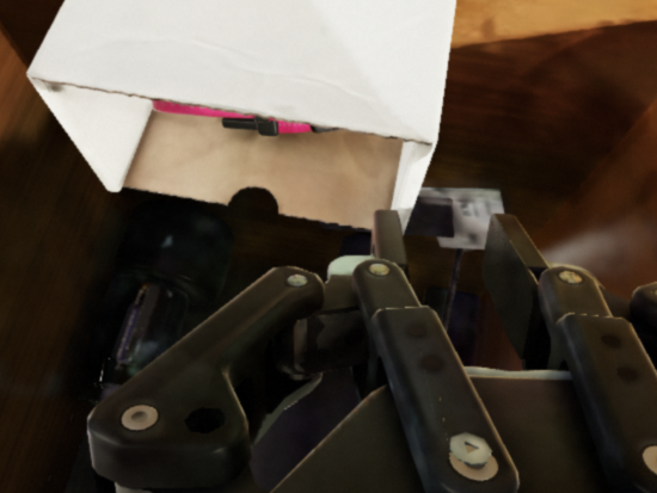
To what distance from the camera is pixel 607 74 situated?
0.254 metres

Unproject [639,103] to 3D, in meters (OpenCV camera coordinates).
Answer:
(0.147, -0.068, 0.266)

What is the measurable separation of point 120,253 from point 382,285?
0.390m

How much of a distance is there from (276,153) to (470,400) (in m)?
0.212

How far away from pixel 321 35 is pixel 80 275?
1.061 ft

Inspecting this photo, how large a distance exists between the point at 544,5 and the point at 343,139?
105 millimetres

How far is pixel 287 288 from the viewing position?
4.65 inches

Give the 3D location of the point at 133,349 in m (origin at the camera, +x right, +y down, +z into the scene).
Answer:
(-0.153, 0.081, 0.439)

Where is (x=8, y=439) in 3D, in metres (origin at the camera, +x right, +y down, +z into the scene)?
(-0.220, 0.133, 0.384)

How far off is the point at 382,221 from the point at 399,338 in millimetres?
65

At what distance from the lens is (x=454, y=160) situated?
33.9 cm

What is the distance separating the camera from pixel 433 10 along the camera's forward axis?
0.684 ft

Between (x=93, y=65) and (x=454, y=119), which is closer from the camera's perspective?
(x=93, y=65)

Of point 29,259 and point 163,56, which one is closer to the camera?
point 163,56

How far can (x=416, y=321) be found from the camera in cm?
10.0

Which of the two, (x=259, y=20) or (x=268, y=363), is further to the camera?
(x=259, y=20)

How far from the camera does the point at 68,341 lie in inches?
17.44

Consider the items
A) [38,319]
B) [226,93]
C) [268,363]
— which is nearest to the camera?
[268,363]

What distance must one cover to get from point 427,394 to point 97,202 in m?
0.419

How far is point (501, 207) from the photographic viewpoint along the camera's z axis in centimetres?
36.9

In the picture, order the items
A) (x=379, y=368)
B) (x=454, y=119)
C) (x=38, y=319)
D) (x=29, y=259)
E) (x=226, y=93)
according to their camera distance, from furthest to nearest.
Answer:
(x=38, y=319)
(x=29, y=259)
(x=454, y=119)
(x=226, y=93)
(x=379, y=368)

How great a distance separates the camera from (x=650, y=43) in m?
0.234

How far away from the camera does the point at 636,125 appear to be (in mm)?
279
